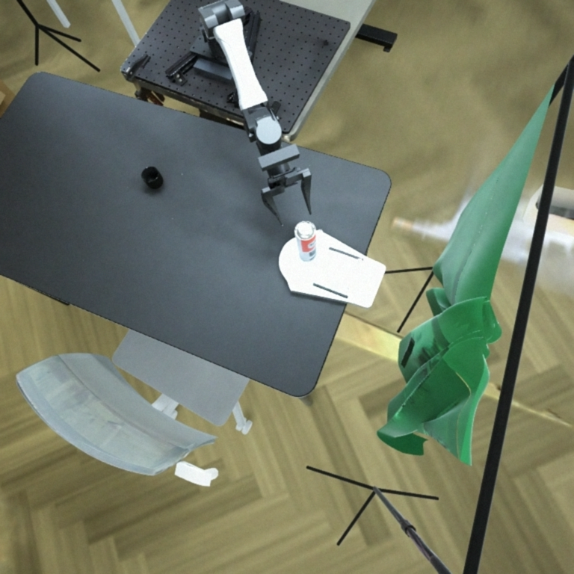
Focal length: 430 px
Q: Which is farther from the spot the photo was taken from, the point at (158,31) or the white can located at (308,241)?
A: Between the point at (158,31) and the white can located at (308,241), the greater distance from the camera belongs to the point at (158,31).
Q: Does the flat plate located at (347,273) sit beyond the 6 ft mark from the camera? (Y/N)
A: N
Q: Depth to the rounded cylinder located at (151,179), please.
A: Judging by eye, the rounded cylinder located at (151,179) is 4.3 ft from the camera.
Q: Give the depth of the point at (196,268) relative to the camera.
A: The camera sees the point at (196,268) at a depth of 4.0 ft.
